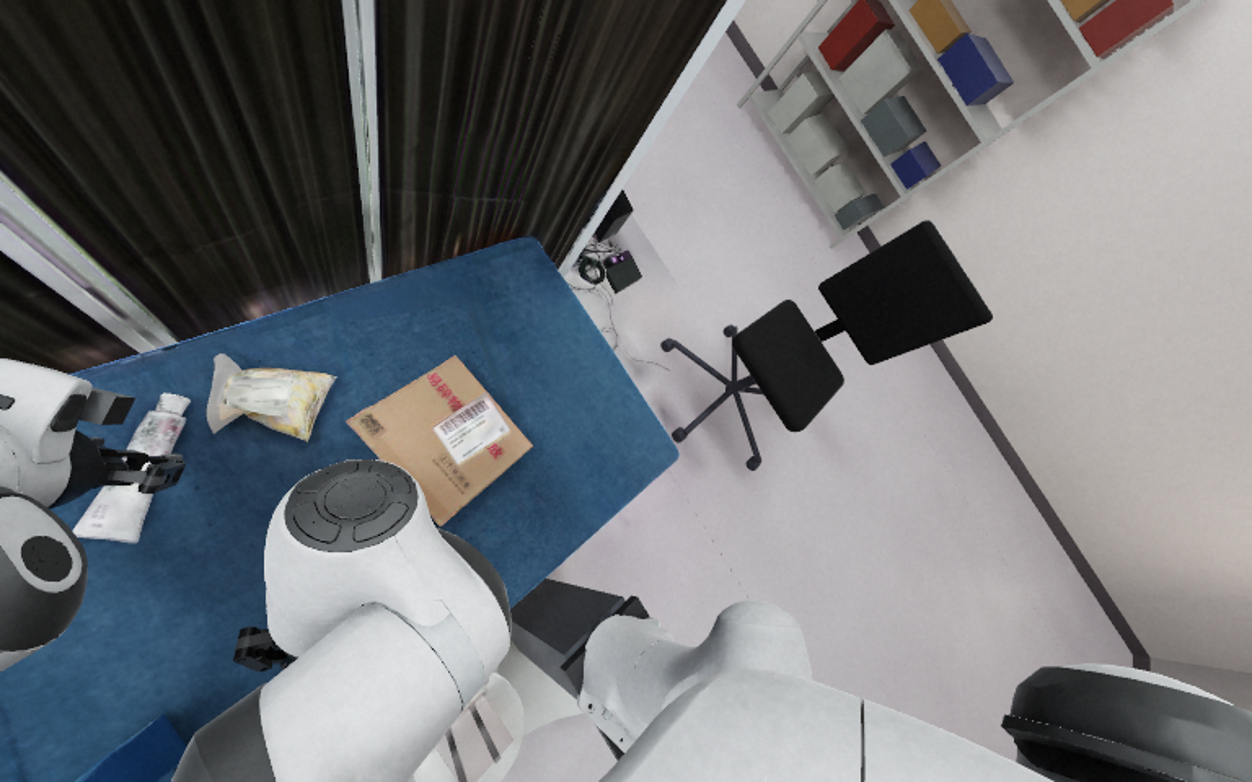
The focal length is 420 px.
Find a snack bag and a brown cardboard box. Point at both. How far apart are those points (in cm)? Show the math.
Snack bag: pixel (295, 406), depth ≈ 61.6 cm
Brown cardboard box: pixel (452, 419), depth ≈ 66.2 cm
Gap across the image ≈ 21.3 cm
Depth gap = 66.2 - 61.6 = 4.6 cm
Distance = sqrt(gap across the image^2 + depth gap^2) = sqrt(21.3^2 + 4.6^2) = 21.8 cm
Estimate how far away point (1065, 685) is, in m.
0.202
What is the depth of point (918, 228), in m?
1.373
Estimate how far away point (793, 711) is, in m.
0.169
